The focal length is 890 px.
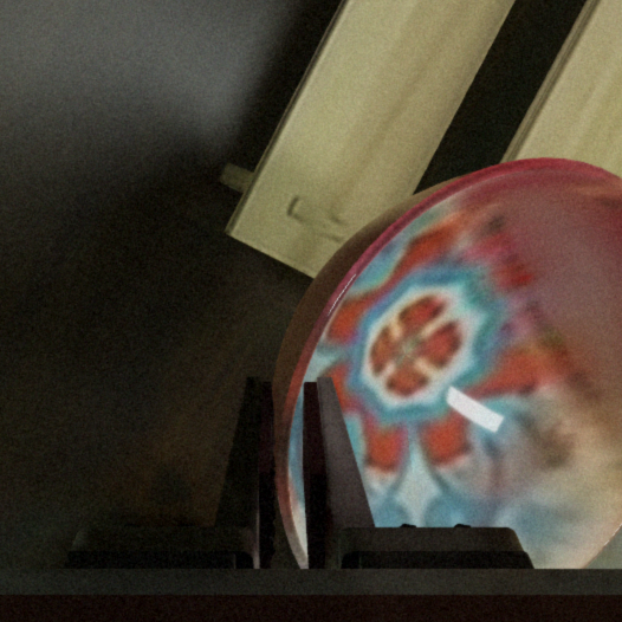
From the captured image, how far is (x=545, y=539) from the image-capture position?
0.244m

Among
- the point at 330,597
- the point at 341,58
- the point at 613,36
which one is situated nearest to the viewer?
the point at 330,597

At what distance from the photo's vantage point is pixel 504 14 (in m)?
0.380

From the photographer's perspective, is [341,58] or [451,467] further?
[341,58]

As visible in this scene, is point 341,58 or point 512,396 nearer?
point 512,396

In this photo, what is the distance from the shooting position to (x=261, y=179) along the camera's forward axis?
0.362 m

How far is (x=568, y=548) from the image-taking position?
0.242 m

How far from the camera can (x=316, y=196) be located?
1.219ft

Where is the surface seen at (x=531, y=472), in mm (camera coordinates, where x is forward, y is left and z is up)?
(254, -62, -46)

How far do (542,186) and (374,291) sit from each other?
0.048m

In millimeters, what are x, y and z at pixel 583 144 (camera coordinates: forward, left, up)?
(339, -103, 63)

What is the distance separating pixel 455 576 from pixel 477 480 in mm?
143

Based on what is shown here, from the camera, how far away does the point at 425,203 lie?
0.180m

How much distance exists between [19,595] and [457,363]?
6.47 inches

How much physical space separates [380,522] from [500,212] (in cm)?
8.7

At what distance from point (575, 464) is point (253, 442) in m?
0.119

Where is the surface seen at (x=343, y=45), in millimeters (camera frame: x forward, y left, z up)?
(359, -13, 107)

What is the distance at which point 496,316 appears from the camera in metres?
0.248

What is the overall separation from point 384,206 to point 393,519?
17.6 cm

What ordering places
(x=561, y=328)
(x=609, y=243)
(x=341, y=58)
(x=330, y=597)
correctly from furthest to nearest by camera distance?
(x=341, y=58) → (x=561, y=328) → (x=609, y=243) → (x=330, y=597)

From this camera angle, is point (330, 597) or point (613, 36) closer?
point (330, 597)

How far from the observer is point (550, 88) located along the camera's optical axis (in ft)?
1.077

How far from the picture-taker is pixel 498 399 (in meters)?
0.255
